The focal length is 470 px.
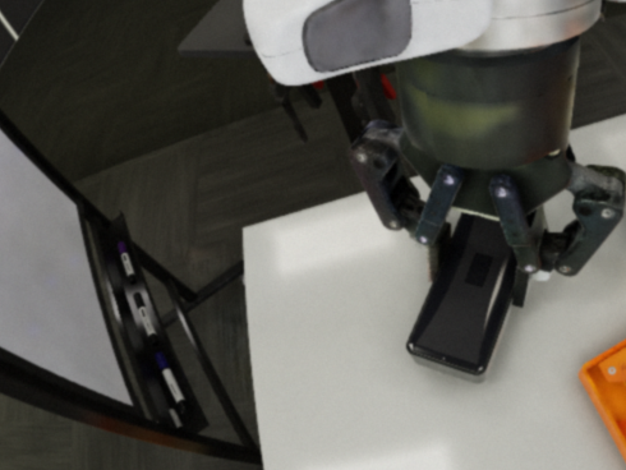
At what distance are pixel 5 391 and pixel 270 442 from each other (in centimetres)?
42.2

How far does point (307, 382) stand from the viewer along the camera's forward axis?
12.10 inches

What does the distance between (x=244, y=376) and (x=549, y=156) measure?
1447 millimetres

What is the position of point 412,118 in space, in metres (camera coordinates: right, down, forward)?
(0.038, -0.046, 0.177)

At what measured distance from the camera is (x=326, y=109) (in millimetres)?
1979

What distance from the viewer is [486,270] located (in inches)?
10.41

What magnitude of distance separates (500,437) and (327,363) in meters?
0.121

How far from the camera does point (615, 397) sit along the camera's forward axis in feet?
0.749

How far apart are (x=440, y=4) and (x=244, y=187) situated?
71.76 inches

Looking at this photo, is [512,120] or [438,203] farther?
[438,203]

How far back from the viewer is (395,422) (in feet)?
0.902

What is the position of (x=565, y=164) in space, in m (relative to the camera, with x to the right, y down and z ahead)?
(0.105, -0.028, 0.177)

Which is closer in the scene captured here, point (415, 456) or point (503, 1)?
point (503, 1)

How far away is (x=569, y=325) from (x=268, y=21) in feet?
0.830

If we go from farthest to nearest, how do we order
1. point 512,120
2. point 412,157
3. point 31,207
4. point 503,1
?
point 31,207 > point 412,157 > point 512,120 > point 503,1

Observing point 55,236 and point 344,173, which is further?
point 344,173

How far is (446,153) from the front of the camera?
0.171 m

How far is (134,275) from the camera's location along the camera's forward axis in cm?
108.6

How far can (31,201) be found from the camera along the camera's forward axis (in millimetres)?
853

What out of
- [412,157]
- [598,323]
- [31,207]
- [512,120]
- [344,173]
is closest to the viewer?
[512,120]

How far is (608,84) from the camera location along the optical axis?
154.9 cm

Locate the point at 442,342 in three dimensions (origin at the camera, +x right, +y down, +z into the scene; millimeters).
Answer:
(70, 62, 253)

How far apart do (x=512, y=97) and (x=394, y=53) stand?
0.048 metres
